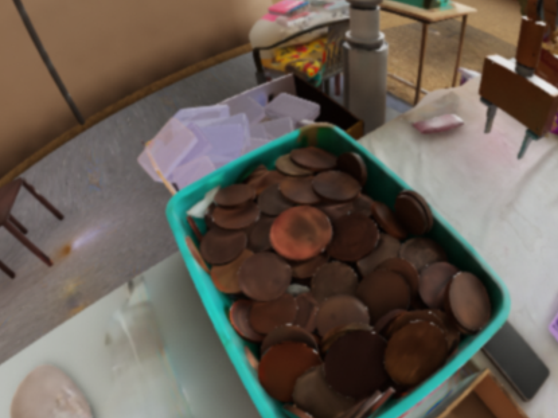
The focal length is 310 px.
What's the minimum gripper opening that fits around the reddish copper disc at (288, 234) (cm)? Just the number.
9.3
